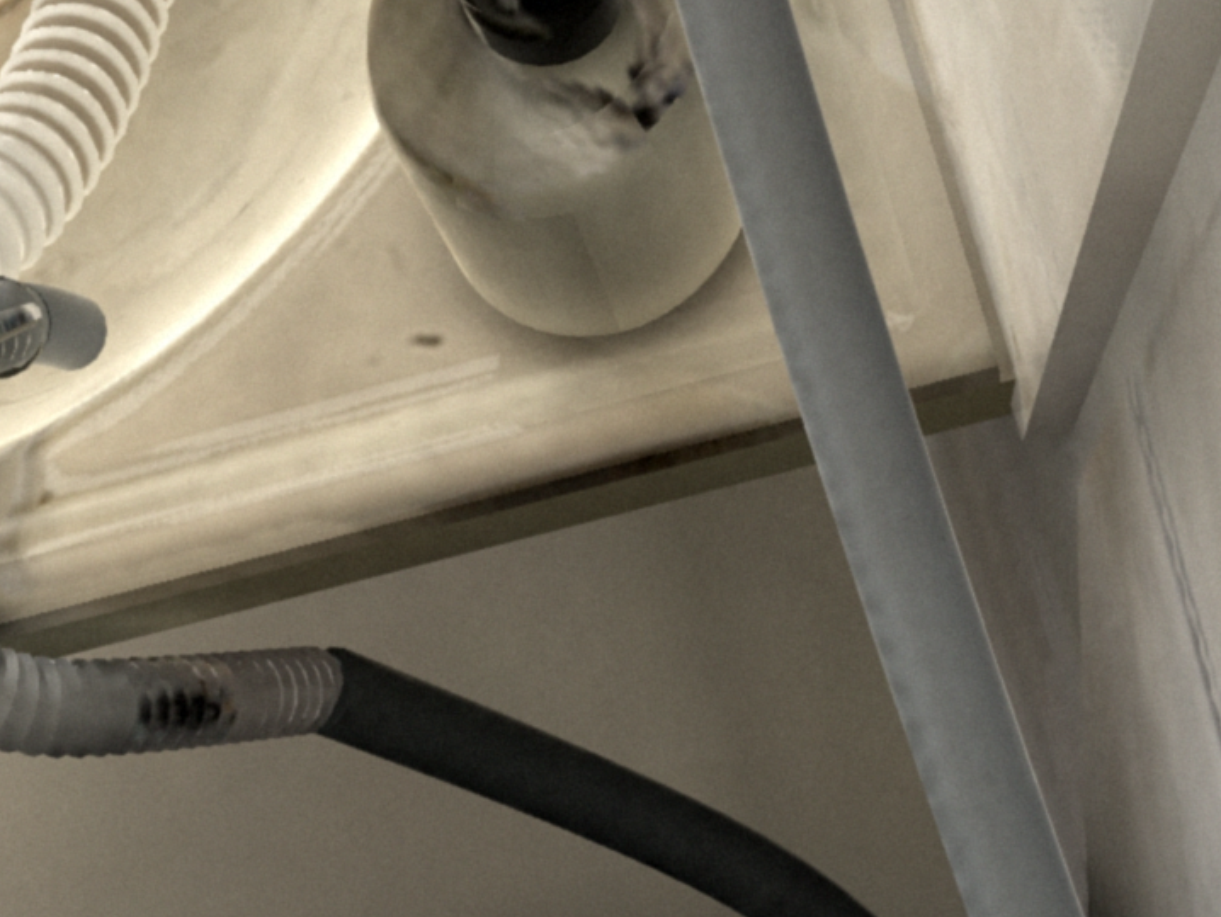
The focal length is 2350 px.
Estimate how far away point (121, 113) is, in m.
0.698
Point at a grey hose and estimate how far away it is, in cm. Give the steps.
Location: (886, 467)
Edges: (816, 459), (919, 426)
Span in pixels = sqrt((919 - 816)^2 + (459 - 426)^2) = 108 px
True span ≈ 1.5 cm
Depth = focal length * true span / span in pixels = 2350 * 1.5 / 108 = 32.6 cm
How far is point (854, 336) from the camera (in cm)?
31.6
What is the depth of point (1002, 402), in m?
0.518
